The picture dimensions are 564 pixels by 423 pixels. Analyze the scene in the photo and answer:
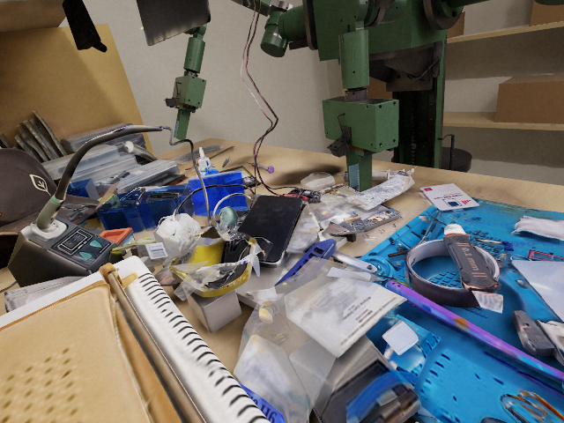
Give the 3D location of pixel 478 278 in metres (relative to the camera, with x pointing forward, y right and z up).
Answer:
(0.304, 0.186, -0.063)

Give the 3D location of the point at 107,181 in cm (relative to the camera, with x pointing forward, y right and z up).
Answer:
(57.2, -31.0, 5.4)

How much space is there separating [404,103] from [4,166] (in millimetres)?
1042

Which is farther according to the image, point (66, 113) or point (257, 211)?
point (66, 113)

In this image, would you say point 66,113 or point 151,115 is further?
point 151,115

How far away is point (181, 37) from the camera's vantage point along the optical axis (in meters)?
1.947

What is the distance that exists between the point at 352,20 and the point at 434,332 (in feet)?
1.417

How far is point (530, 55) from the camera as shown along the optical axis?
1.730 meters

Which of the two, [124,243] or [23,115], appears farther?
[23,115]

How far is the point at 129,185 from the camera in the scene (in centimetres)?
80.5

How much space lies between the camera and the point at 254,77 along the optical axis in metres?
2.334

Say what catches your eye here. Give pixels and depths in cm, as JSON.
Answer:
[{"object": "soldering iron", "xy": [46, 221], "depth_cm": 42.8}, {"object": "blue parts box", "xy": [118, 215], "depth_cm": 58.4}, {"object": "white flat packet", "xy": [347, 296], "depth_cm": 31.6}, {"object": "dark tape roll", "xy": [425, 287], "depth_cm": 32.4}]

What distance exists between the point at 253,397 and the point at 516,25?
2.262 metres

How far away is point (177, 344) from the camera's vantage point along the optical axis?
21.7 centimetres

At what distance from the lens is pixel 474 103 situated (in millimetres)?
2027

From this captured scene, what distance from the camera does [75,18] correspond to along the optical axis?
0.638 meters

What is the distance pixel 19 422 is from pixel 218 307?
19.1cm

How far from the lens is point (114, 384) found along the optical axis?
0.548ft
